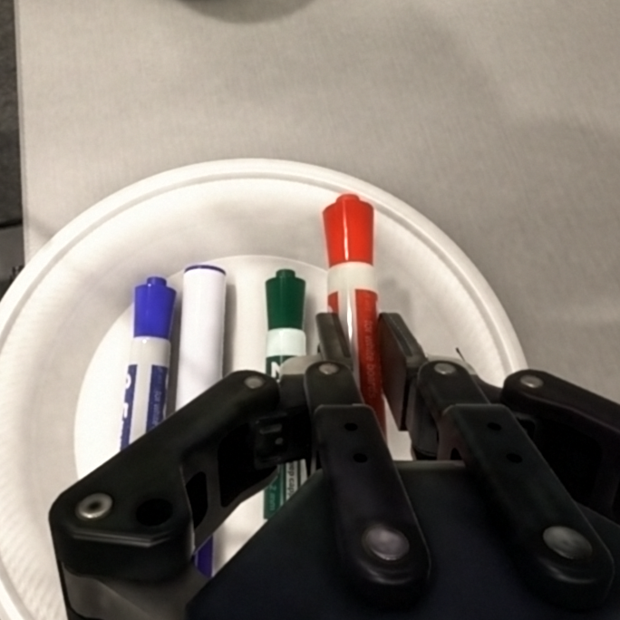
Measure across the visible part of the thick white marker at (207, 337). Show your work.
Physical size ≈ 1.8 cm
Endpoints: (180, 336), (222, 339)
Apparent size = √((222 - 180)² + (339 - 336)²) = 42 px
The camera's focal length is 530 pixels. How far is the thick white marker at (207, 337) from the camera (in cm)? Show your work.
Depth = focal length × physical size / apparent size = 530 × 1.8 / 42 = 22.7 cm
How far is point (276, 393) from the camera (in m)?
0.120
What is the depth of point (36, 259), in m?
0.222
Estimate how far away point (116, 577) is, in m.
0.084
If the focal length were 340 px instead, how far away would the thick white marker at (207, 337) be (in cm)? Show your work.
Depth = focal length × physical size / apparent size = 340 × 1.8 / 42 = 14.6 cm
